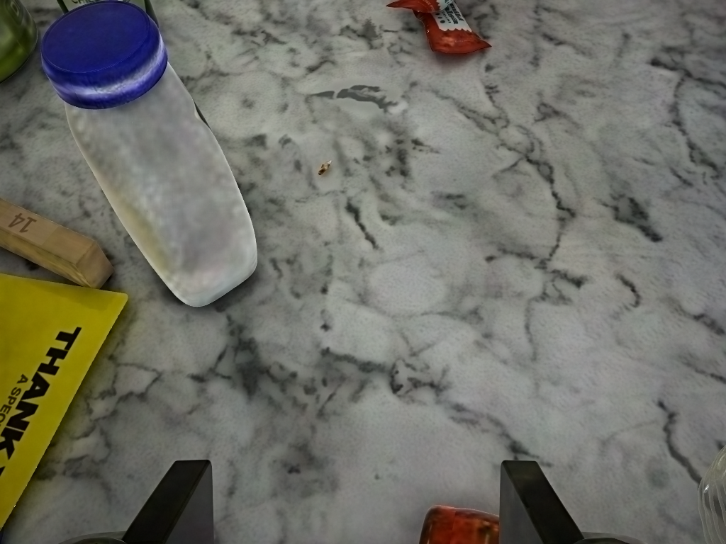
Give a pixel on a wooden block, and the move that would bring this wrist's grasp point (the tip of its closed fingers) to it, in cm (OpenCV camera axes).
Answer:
(38, 239), offset (-15.0, -6.2, 20.1)

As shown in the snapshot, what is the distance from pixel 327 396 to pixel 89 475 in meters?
0.104

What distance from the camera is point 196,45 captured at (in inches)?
18.04

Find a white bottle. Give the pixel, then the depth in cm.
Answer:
[160,202], 28.0 cm

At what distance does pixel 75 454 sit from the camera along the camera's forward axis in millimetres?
324

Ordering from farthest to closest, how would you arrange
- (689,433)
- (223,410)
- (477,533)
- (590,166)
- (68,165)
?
(68,165) → (590,166) → (223,410) → (689,433) → (477,533)

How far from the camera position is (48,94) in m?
0.447

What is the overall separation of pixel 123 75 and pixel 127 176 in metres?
0.039

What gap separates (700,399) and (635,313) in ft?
0.148

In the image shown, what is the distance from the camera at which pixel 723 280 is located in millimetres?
340

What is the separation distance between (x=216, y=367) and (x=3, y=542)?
0.108 m

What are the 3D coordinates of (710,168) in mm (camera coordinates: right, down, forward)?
(170, -51, 374)

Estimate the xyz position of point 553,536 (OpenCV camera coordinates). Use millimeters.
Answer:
(29, 40, 116)

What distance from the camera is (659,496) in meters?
0.292

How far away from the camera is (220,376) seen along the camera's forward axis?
1.107 ft

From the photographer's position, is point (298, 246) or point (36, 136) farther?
point (36, 136)

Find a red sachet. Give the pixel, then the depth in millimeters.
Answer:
(440, 23), 433 millimeters

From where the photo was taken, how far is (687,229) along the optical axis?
0.356 m

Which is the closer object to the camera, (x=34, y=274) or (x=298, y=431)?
(x=298, y=431)

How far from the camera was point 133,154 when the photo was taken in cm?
27.1
